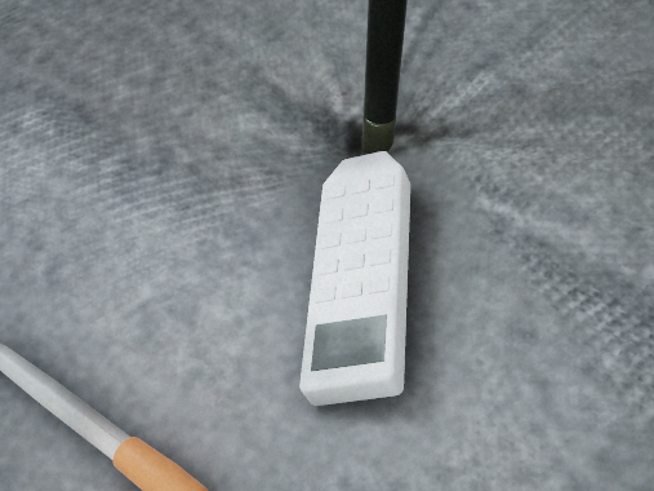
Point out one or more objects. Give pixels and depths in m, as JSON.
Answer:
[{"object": "tapered rod", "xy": [110, 436], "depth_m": 0.403}]

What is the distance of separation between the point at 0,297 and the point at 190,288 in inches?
3.81

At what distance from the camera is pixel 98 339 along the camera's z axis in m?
0.45

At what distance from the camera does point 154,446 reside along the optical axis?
1.346 feet

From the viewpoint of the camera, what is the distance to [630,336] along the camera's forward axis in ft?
1.31

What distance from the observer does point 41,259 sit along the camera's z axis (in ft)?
1.56

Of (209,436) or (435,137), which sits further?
(435,137)

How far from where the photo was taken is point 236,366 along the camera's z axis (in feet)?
1.41

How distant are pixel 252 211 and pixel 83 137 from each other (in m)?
0.11

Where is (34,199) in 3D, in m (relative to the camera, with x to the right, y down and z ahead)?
(-0.157, -0.024, 0.499)

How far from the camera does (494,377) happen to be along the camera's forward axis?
15.85 inches

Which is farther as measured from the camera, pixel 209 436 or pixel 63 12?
pixel 63 12

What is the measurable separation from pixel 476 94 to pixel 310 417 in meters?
0.21

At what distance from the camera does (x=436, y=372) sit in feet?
1.34

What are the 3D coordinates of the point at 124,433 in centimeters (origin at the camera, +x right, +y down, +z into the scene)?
(-8.8, 8.2, 40.6)

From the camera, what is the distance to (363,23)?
55.4cm

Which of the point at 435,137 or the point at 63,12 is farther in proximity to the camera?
the point at 63,12

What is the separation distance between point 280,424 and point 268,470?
2.2 cm
